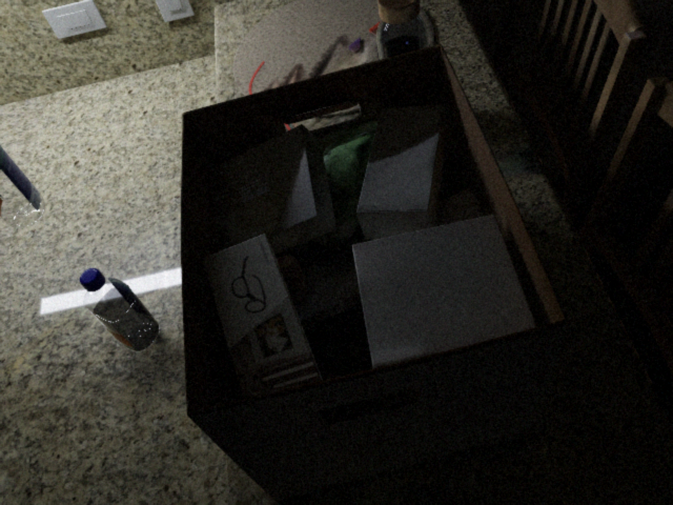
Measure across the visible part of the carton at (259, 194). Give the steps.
True size: about 14.5 cm
Edge pixels: (213, 203), (327, 181)
Size in pixels = sqrt((327 - 213)^2 + (203 - 181)^2) = 116 px
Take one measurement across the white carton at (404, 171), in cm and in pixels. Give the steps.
True size: about 8.5 cm
Edge pixels: (367, 166), (441, 177)
Size in pixels = sqrt((441 - 367)^2 + (177 - 166)^2) = 75 px
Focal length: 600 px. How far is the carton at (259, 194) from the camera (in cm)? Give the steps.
Distance from the camera = focal length * true size / size in pixels = 600 * 14.5 / 116 = 75.0 cm
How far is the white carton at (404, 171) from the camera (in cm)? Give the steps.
Distance from the camera = focal length * true size / size in pixels = 600 * 8.5 / 75 = 68.0 cm
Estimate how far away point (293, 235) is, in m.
0.689
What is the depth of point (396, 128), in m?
0.708
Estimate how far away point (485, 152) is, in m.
0.616
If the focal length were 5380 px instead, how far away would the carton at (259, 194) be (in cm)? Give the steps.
Distance from the camera = focal length * true size / size in pixels = 5380 * 14.5 / 116 = 672.5 cm
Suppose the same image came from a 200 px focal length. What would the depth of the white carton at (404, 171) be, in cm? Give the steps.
Distance from the camera = focal length * true size / size in pixels = 200 * 8.5 / 75 = 22.7 cm
